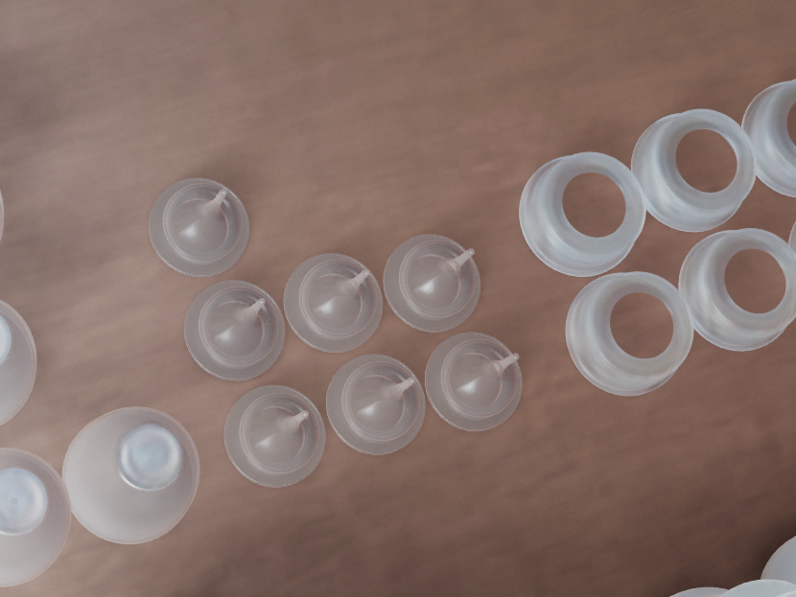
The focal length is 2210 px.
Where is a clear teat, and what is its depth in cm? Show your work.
Location: (324, 303)
Opposite edges: (283, 302), (382, 302)
Apparent size = 382 - 283 = 99 px
Actual size: about 3.5 cm
Distance = focal length * actual size / apparent size = 2210 * 3.5 / 99 = 78.1 cm
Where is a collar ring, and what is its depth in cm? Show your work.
Location: (729, 324)
Opposite edges: (737, 230), (737, 350)
Apparent size = 350 - 230 = 120 px
Actual size: about 4.4 cm
Distance = focal length * actual size / apparent size = 2210 * 4.4 / 120 = 81.0 cm
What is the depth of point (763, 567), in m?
0.782
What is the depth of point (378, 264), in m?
0.775
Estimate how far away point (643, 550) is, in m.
0.774
